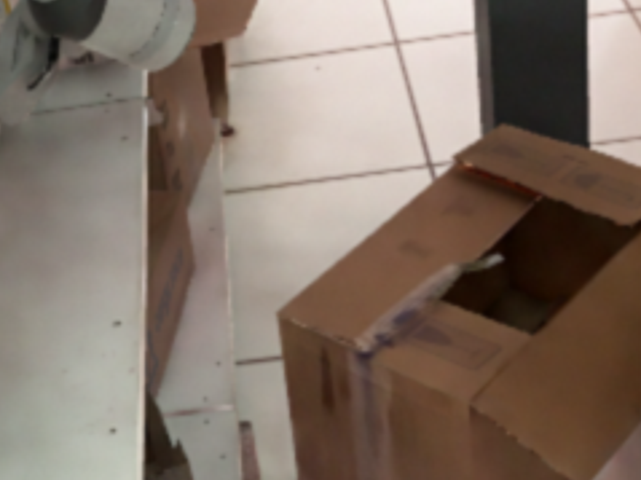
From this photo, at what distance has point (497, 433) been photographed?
5.462ft

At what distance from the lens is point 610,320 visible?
1.712 metres

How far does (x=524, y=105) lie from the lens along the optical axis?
2.162 metres

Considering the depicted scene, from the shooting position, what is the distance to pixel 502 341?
66.03 inches

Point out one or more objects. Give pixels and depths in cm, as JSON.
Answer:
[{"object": "brown carton", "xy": [476, 457], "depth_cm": 164.0}]

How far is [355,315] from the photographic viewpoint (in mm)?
1735

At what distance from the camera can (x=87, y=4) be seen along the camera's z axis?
127.3cm
